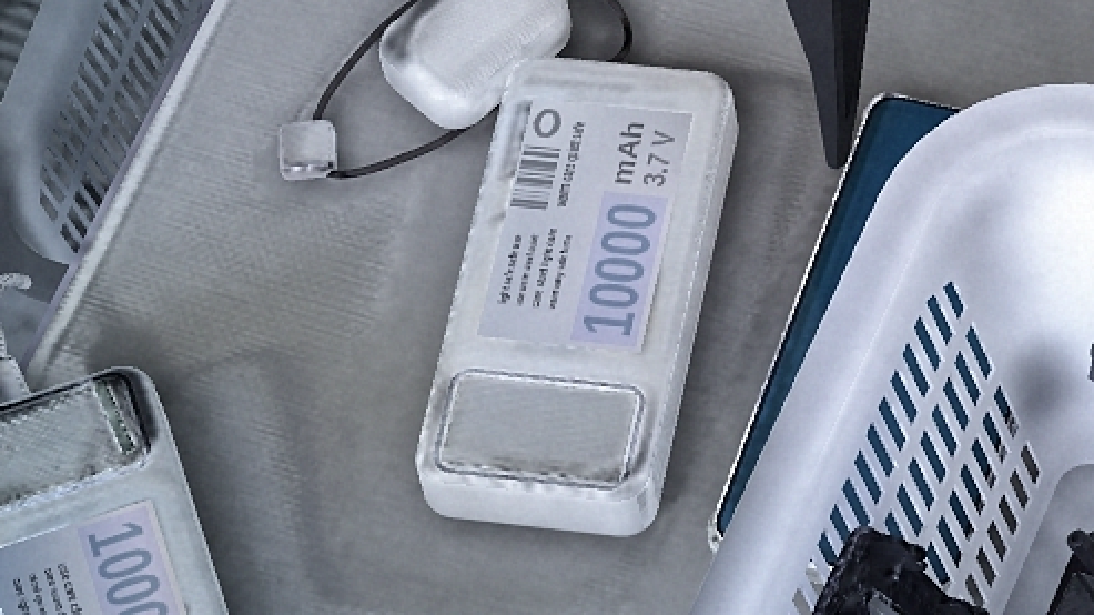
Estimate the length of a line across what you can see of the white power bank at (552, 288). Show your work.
Real size ≈ 7.2 cm
Opposite edges: (462, 269), (698, 320)
Size in the image = √((698 - 462)² + (320 - 269)²) = 241 px
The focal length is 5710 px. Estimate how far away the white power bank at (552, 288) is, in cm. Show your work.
Depth = focal length · real size / size in the image = 5710 · 7.2 / 241 = 170.6 cm
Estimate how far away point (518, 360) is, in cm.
167.6
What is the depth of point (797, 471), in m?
1.518
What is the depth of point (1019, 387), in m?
1.629
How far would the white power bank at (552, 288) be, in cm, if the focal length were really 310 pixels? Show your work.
Depth = focal length · real size / size in the image = 310 · 7.2 / 241 = 9.3 cm
